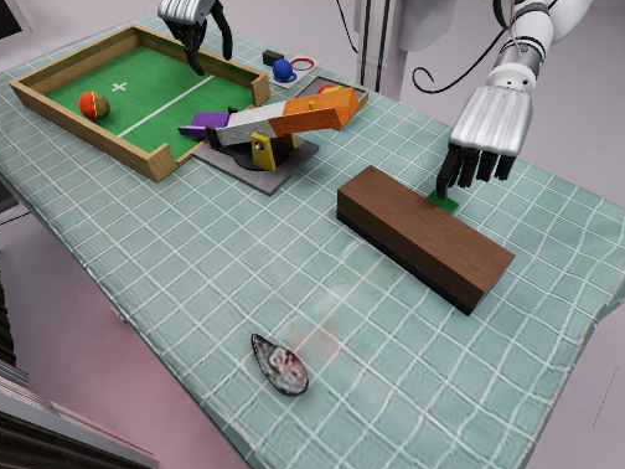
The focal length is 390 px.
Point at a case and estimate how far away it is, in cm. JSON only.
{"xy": [394, 231], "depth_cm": 50.0}
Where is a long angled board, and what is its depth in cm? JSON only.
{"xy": [337, 109], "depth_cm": 49.8}
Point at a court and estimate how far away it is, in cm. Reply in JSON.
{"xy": [145, 125], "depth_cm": 73.5}
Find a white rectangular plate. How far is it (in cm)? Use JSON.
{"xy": [298, 73], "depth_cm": 84.0}
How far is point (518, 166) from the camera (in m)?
0.659
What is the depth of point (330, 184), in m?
0.639
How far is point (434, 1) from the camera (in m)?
0.819
